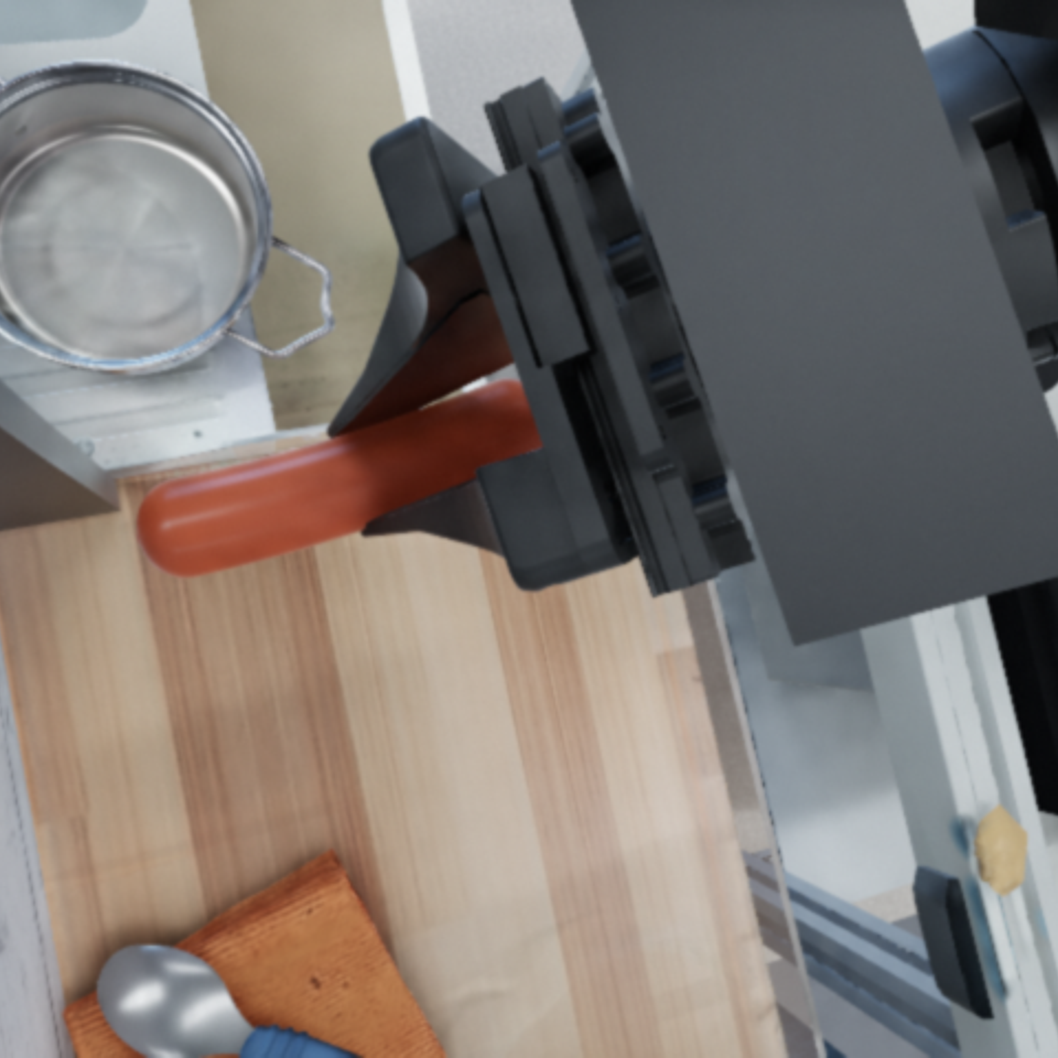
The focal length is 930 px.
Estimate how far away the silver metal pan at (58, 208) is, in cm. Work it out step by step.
Actual size ~ 9.9 cm
Opposite edges: (114, 60), (114, 374)
Size in the image = 374 - 60 = 314 px
Depth = focal length * actual size / size in the image = 930 * 9.9 / 314 = 29.3 cm
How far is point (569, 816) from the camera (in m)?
0.349
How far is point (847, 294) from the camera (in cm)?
8.0
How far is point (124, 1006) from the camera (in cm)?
29.2
